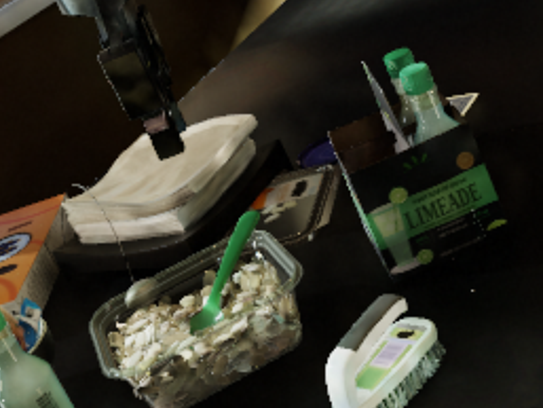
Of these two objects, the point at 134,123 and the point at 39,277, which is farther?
the point at 134,123

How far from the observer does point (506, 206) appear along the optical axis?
88.1cm

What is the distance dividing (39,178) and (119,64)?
1495 mm

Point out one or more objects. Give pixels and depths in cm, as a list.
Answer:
- dark napkin tray [263, 161]: 111.2 cm
- cardboard bottle carrier [383, 176]: 79.7 cm

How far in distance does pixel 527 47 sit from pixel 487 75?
75 millimetres

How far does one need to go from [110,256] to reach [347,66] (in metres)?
0.548

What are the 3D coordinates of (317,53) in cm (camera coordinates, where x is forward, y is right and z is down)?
(155.7, 7.7, -25.1)

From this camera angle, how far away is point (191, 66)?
2.617 metres

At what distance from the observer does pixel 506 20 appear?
1332 mm

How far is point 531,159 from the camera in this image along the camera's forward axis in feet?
3.086

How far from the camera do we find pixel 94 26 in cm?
228.6

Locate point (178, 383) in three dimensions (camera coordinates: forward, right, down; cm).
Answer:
(77.4, -7.6, 14.6)

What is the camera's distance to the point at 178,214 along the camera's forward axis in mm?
1019

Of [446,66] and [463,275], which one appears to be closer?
[463,275]

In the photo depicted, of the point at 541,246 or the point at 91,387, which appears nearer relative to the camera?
the point at 541,246

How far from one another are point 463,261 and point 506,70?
1.375ft

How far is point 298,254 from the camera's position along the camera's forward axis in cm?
95.8

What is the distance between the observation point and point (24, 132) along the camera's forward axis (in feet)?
6.718
